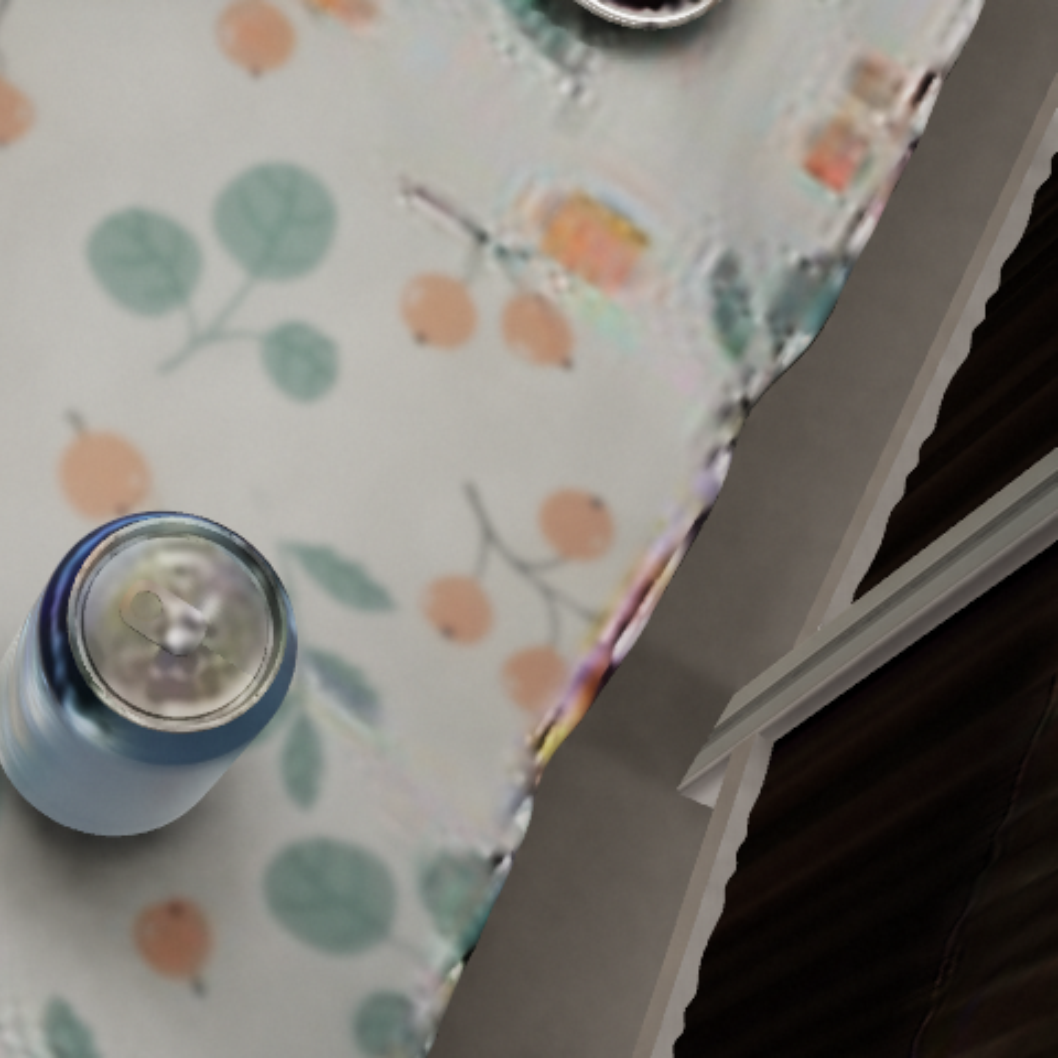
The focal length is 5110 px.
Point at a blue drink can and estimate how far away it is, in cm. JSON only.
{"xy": [89, 706], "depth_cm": 126.3}
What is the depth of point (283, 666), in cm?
127.3
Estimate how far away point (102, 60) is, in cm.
141.8
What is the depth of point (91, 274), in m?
1.402
